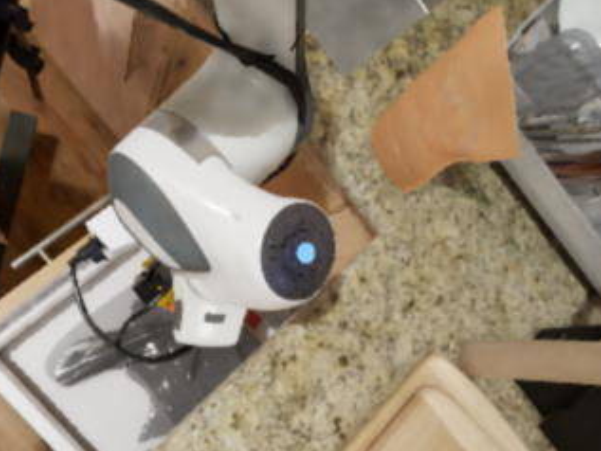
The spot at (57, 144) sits 1303 millimetres from the camera.
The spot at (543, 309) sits 759 millimetres from the camera.
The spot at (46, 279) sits 495 millimetres from the camera.
